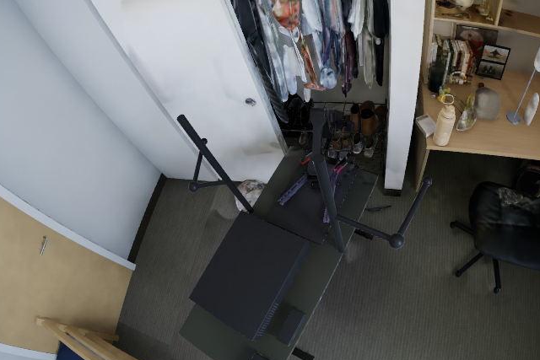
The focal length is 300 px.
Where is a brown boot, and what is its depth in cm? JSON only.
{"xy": [375, 123], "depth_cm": 180.7}
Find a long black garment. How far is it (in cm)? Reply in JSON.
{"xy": [257, 46], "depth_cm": 136.6}
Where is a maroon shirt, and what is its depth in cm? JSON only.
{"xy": [349, 40], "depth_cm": 139.5}
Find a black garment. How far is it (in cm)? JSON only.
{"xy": [380, 24], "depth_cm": 117.1}
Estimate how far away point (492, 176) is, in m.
2.11
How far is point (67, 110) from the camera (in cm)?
160.0
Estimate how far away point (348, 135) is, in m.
2.13
